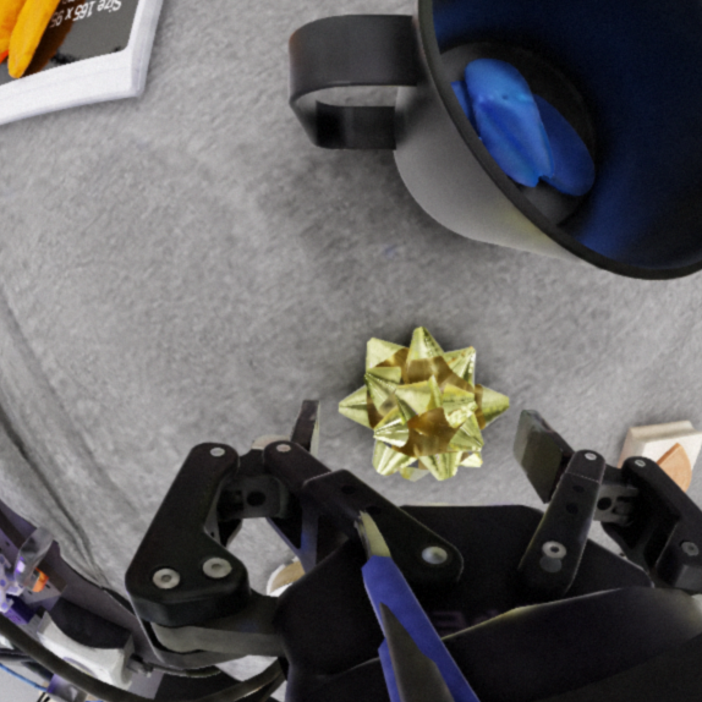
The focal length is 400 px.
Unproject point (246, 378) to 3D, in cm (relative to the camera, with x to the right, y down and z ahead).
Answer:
(-4.8, 1.3, 17.7)

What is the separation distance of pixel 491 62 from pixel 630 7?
0.055 metres

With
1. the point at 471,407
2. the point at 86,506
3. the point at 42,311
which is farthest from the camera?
the point at 86,506

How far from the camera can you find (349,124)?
0.381ft

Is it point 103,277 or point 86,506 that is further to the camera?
point 86,506

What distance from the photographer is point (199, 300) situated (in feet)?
0.544

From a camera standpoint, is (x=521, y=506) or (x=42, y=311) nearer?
(x=521, y=506)

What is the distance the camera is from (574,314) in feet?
0.538

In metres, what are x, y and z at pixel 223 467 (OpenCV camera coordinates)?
(-0.033, 0.031, 0.098)

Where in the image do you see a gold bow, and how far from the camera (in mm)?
[427, 423], 169 mm

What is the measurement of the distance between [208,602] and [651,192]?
14.6 centimetres

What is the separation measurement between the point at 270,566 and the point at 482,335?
0.180m

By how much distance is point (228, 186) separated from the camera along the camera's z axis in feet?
0.495

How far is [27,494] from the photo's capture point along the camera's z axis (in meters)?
0.196

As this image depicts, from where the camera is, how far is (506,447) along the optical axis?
184 mm

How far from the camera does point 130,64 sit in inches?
4.67

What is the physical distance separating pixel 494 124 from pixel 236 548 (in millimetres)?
244

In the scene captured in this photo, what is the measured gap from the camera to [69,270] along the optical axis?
0.163 meters

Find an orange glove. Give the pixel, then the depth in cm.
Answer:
(16, 42), 10.2 cm
